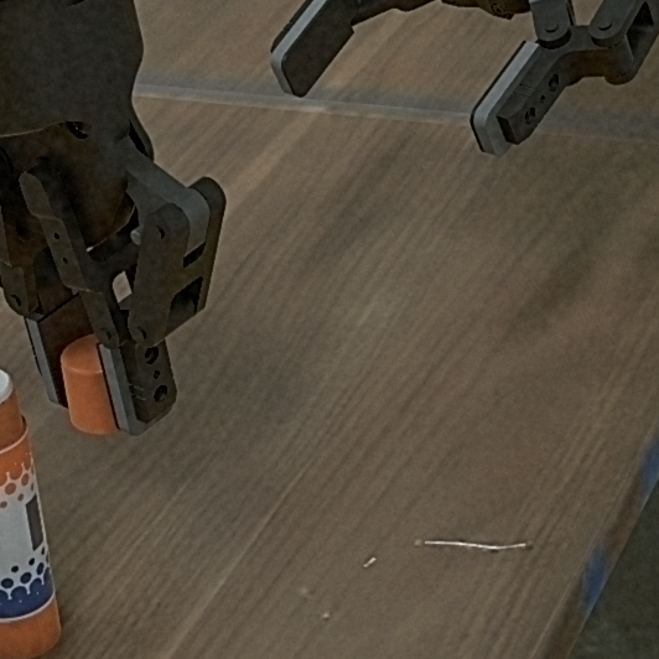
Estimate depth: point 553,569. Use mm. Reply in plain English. From the viewpoint of this photo, point 553,569 is 784 mm away.
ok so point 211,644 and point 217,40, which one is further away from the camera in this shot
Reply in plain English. Between point 211,644 and point 217,40, the object deeper in the scene is point 217,40.
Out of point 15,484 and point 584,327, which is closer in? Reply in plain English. Of point 15,484 and point 584,327, the camera is closer to point 15,484.
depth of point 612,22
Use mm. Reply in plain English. Looking through the camera, point 612,22 is about 835 mm away.
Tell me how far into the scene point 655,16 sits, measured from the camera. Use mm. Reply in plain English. Point 655,16 sits 854 mm from the camera.
